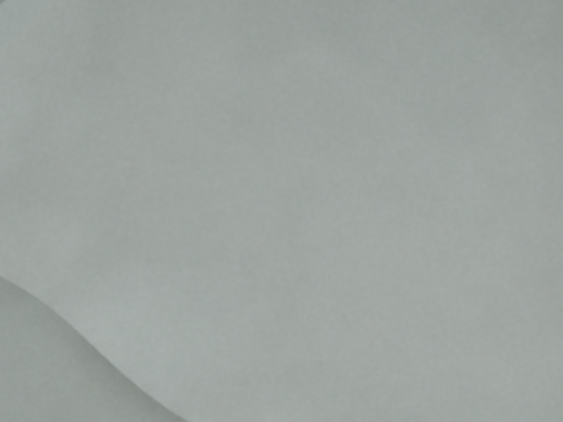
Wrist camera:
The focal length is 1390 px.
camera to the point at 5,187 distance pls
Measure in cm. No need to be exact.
That's 29cm.

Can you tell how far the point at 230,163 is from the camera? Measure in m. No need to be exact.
Roughly 0.29m.

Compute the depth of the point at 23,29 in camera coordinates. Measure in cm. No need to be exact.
Roughly 27cm from the viewpoint.

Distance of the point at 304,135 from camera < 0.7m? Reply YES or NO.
YES

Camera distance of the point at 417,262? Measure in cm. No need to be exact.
It's 31cm away.

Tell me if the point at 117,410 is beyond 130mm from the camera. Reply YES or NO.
YES

